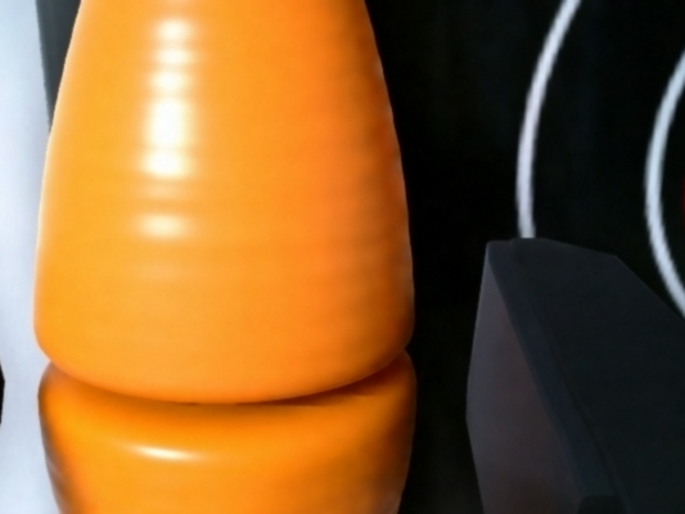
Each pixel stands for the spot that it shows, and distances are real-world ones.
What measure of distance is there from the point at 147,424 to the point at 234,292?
0.048 feet

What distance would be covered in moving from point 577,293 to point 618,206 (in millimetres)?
31

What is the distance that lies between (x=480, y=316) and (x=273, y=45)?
0.035m

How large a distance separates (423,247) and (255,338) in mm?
40

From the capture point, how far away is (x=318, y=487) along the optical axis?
0.072 meters

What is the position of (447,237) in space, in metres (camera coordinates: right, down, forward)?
(0.012, -0.002, 0.102)

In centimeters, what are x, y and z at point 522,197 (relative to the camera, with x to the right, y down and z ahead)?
(2.1, -0.7, 10.1)

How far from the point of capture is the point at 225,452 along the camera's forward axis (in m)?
0.069

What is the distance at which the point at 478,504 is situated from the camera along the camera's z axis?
115 millimetres

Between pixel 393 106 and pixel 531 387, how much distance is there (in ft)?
0.139

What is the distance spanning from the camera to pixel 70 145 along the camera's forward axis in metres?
0.069

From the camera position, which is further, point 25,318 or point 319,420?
point 25,318

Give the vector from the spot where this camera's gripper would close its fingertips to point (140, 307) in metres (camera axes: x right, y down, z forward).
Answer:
(-0.004, -0.001, -0.024)

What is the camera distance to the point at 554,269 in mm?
78

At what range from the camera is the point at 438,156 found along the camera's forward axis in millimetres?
99

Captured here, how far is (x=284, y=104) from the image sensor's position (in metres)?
0.066

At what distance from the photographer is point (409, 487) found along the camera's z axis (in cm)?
11.4

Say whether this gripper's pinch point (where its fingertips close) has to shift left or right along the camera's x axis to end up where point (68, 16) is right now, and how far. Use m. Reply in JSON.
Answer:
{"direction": "left", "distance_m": 0.019}

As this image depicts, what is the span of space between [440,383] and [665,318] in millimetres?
41

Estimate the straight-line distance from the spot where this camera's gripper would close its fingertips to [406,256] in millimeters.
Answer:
22

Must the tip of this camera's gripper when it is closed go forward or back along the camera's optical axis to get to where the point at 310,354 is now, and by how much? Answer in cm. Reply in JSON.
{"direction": "back", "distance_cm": 2.2}

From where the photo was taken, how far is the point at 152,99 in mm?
65

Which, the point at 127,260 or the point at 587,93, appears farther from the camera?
the point at 587,93

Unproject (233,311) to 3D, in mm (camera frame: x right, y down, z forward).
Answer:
(-8, 4, 66)
